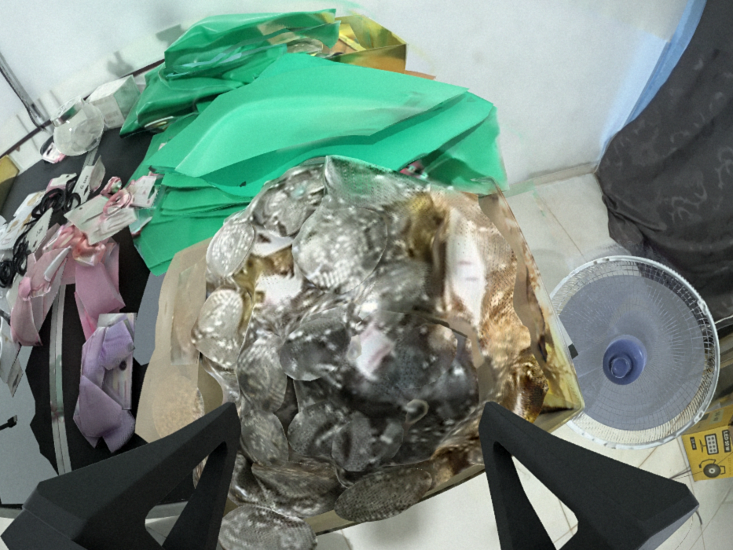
the point at (x=339, y=108) depth estimate:
0.21 meters
depth at the lilac bows at (x=100, y=422):
0.17 meters
distance camera to the hair tie card at (x=81, y=191):
0.28 meters
foreground pick, the point at (x=190, y=38) vs the green bags at (x=309, y=110):
the green bags at (x=309, y=110)
the point at (x=338, y=511) distance from lens:
0.12 meters
the point at (x=408, y=415) depth value:
0.11 meters
